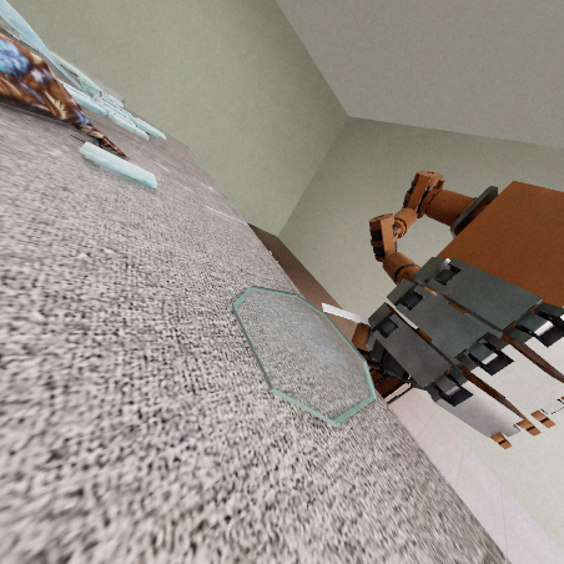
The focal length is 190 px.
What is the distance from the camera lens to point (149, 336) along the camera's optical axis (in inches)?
4.20

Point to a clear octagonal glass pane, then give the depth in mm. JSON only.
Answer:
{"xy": [330, 363], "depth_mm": 167}

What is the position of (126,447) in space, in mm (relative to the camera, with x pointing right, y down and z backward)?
(-55, 60, -67)

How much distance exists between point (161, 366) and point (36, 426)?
4.0 centimetres

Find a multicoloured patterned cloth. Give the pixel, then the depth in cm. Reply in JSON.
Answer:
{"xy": [9, 84], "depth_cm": 24.0}

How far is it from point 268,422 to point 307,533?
0.141 feet

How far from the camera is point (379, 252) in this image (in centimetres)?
66.2

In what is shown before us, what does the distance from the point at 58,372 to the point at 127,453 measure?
4.2cm

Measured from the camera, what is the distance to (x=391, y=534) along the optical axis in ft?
0.269

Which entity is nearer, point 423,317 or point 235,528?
point 235,528

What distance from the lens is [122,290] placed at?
124 millimetres

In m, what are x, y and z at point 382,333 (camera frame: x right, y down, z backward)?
(0.109, 0.059, -0.197)

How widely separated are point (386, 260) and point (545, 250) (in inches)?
14.47

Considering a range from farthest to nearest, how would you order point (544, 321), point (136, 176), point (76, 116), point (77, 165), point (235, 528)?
point (76, 116) → point (136, 176) → point (77, 165) → point (544, 321) → point (235, 528)

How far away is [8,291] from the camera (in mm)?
91

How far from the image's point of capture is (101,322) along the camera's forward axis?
10.0cm

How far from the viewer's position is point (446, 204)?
691 mm

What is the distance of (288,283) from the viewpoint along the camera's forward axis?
284mm

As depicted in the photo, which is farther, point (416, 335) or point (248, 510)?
point (416, 335)
